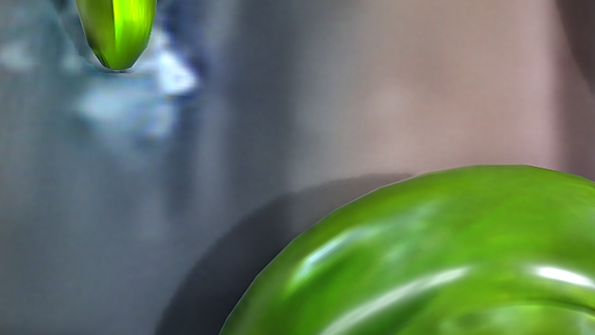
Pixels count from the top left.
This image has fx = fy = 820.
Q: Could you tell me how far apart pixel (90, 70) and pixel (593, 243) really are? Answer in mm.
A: 107
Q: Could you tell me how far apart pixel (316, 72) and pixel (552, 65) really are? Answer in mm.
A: 53
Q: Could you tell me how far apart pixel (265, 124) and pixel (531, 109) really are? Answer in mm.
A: 59
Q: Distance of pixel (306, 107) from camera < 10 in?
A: yes
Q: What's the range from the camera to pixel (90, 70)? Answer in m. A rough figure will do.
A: 0.17
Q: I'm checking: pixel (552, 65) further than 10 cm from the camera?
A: yes
